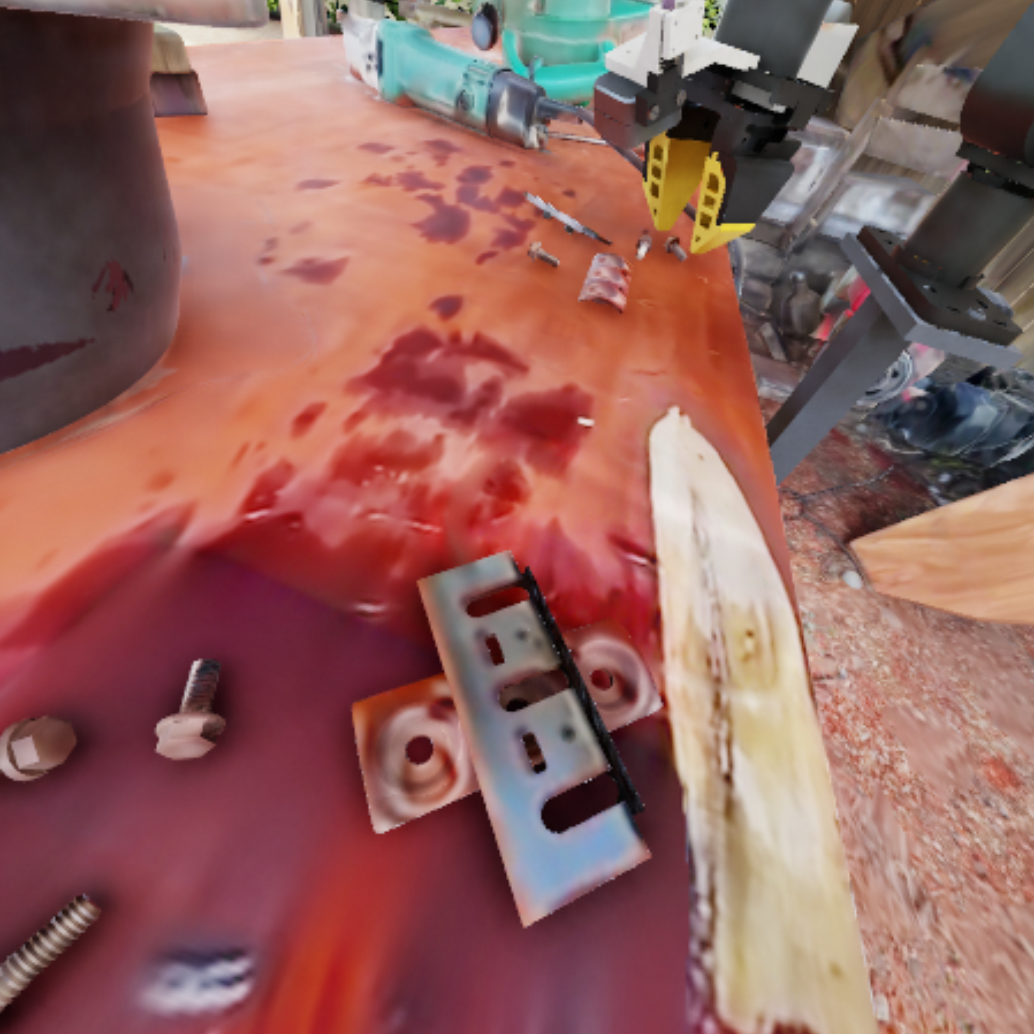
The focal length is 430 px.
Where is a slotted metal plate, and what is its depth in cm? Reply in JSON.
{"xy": [507, 774], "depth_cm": 9.7}
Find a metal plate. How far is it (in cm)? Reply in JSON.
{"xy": [383, 749], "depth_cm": 10.2}
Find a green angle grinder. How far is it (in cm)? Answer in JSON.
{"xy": [420, 72], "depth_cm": 44.8}
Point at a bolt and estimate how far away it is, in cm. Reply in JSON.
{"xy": [37, 738], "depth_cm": 8.6}
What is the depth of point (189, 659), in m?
0.110
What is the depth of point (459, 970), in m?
0.085
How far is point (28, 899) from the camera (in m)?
0.081
